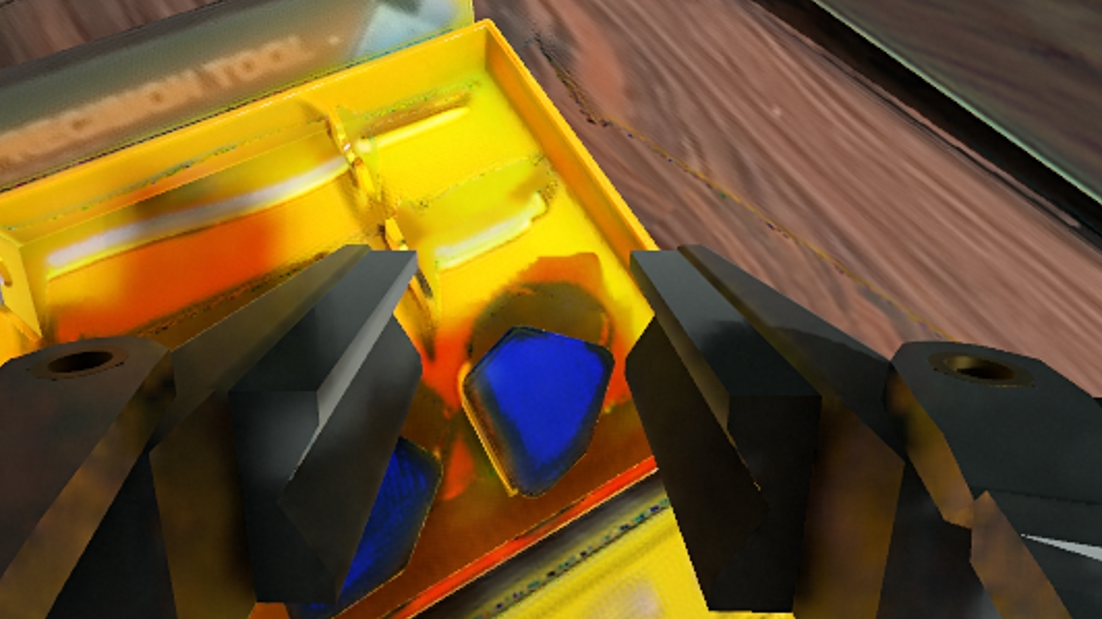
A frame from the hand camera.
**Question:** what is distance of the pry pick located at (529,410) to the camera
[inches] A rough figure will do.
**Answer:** 5 inches

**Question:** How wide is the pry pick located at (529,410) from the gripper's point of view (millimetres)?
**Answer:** 27 millimetres

